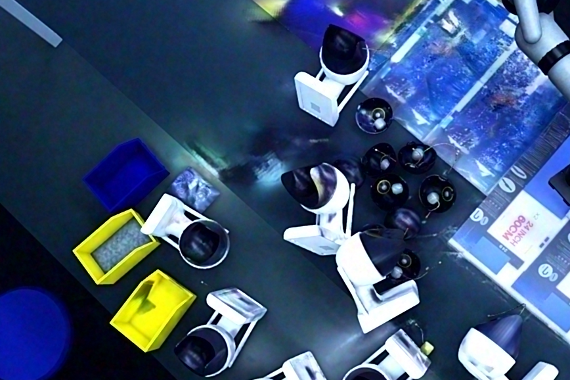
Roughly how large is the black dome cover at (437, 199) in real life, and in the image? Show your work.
Real size ≈ 9.2 cm
Edge pixels: (437, 174), (437, 213)
Apparent size = 213 - 174 = 39 px
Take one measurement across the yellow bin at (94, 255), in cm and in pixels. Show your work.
Real size ≈ 12.6 cm
Edge pixels: (99, 227), (133, 267)
Apparent size = sqrt((133 - 99)^2 + (267 - 227)^2) = 52 px
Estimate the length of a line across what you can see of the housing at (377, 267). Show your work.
Real size ≈ 19.3 cm
Edge pixels: (363, 232), (397, 314)
Apparent size = sqrt((397 - 363)^2 + (314 - 232)^2) = 89 px
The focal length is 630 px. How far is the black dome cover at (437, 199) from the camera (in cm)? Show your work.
Distance from the camera = focal length * real size / apparent size = 630 * 9.2 / 39 = 148.6 cm
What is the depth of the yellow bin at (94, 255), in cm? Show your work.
Distance from the camera = focal length * real size / apparent size = 630 * 12.6 / 52 = 152.7 cm
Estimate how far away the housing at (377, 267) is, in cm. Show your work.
Distance from the camera = focal length * real size / apparent size = 630 * 19.3 / 89 = 136.6 cm
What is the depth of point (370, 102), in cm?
151.1
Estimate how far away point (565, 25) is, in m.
2.255
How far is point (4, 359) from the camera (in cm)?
188.4
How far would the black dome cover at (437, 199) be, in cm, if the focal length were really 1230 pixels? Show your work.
Distance from the camera = focal length * real size / apparent size = 1230 * 9.2 / 39 = 290.2 cm
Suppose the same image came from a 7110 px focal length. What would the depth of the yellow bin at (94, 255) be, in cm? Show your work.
Distance from the camera = focal length * real size / apparent size = 7110 * 12.6 / 52 = 1722.8 cm
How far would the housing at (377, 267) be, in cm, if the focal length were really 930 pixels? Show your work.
Distance from the camera = focal length * real size / apparent size = 930 * 19.3 / 89 = 201.7 cm
